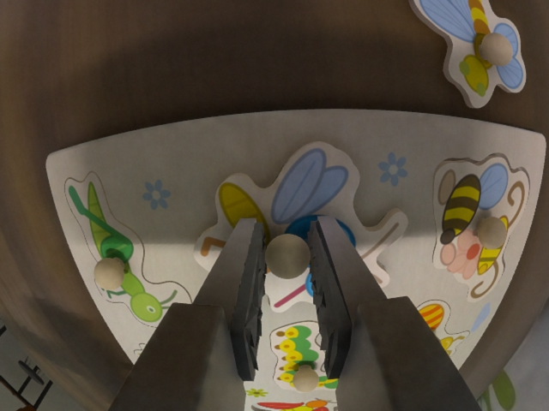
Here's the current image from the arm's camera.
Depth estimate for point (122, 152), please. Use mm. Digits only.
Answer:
68
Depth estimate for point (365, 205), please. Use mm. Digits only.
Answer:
72
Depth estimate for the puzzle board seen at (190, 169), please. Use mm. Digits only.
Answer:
70
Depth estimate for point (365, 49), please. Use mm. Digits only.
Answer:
62
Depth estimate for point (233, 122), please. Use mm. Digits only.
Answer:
65
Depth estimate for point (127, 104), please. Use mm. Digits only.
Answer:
69
